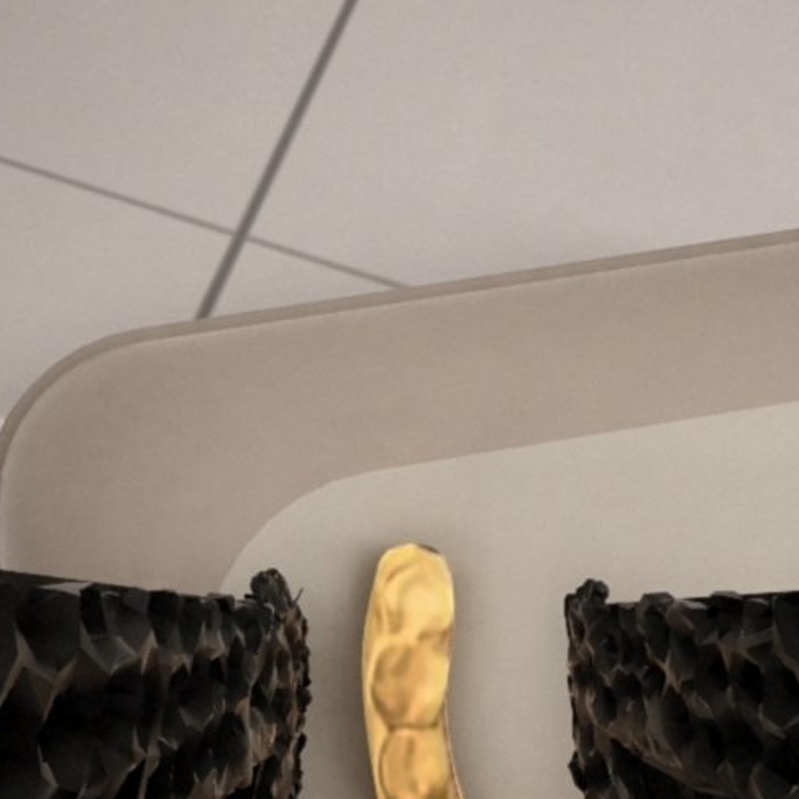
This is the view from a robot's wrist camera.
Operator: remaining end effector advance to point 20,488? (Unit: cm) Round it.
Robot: approximately 6 centimetres
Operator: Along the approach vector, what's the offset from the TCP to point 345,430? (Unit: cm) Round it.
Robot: approximately 5 centimetres
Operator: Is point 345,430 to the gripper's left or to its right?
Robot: left
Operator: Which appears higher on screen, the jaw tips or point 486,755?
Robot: the jaw tips
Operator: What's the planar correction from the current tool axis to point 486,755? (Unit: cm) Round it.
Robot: right by 1 centimetre; down by 3 centimetres
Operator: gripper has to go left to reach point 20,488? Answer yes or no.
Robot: yes
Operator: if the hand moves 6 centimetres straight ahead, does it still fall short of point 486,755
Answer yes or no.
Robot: no
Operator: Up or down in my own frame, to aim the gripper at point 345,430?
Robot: up
